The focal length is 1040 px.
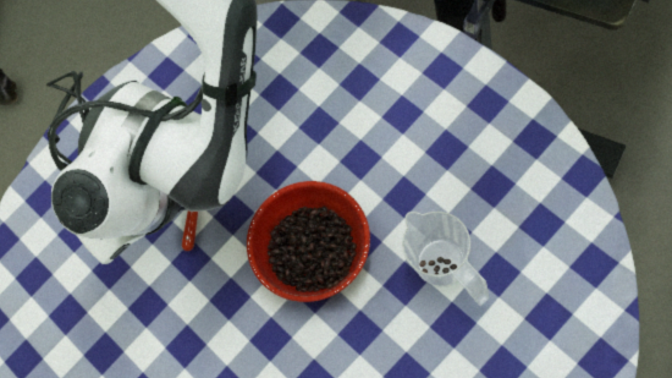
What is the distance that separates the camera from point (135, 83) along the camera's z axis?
1147mm

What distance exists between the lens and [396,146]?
1446 millimetres

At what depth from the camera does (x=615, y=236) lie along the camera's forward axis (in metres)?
1.353

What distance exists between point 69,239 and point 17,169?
3.195 ft

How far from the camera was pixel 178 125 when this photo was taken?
111.1 centimetres

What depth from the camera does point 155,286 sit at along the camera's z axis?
143.5 cm

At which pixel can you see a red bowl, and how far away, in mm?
(255, 245), 1383 mm

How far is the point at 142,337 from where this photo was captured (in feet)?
4.635

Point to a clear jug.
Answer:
[435, 241]

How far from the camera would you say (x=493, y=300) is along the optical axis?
1.352 meters

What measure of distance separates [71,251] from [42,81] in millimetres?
1088

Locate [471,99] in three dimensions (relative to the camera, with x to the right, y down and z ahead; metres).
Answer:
(0.185, -0.124, 1.451)

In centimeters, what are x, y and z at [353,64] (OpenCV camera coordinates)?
(2.5, -18.0, 150.1)

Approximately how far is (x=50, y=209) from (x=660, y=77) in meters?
1.318

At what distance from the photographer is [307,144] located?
1.470m

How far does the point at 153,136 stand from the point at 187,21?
0.149 meters

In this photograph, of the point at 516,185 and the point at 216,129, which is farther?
the point at 516,185
